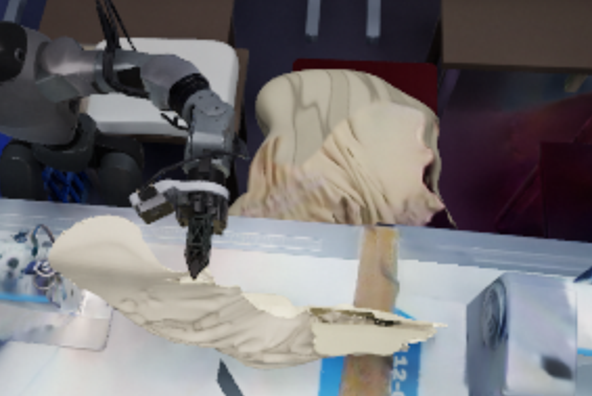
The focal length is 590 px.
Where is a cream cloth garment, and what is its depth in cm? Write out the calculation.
Location: (170, 313)
Edge pixels: (52, 248), (371, 353)
Apparent span = sqrt((371 - 52)^2 + (353 - 248)^2) = 336 px
Physical span: about 46.4 cm
Distance = focal length * physical span / apparent span = 590 * 46.4 / 336 = 81.5 cm
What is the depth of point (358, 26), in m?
2.265
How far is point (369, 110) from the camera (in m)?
1.489
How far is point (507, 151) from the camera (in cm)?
201.9
